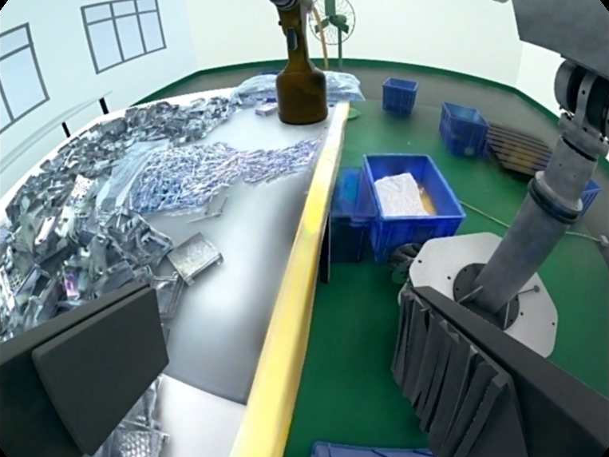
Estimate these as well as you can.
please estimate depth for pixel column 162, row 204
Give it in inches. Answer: around 11.8 in
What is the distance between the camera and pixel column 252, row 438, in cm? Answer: around 12.6 cm
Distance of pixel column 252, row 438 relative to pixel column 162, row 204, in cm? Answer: around 28.4 cm
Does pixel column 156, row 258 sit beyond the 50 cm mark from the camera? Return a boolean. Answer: false
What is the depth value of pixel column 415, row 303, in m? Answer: around 0.058 m
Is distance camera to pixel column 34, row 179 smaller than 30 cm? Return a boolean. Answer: false
